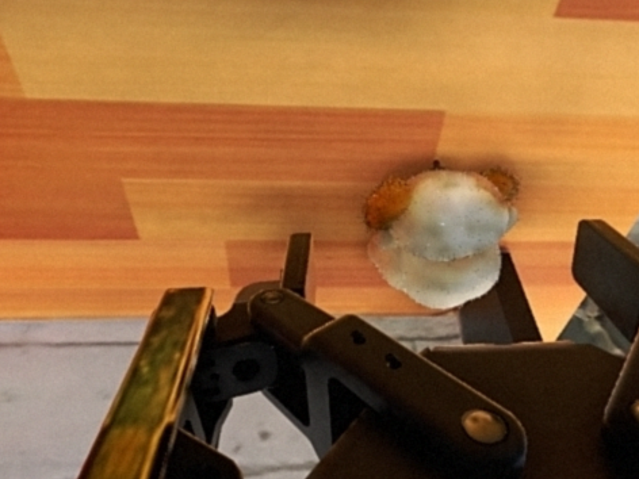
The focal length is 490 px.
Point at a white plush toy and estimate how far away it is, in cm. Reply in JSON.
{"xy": [439, 214], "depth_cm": 14.0}
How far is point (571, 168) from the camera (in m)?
0.174
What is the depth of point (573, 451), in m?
0.074
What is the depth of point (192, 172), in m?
0.164
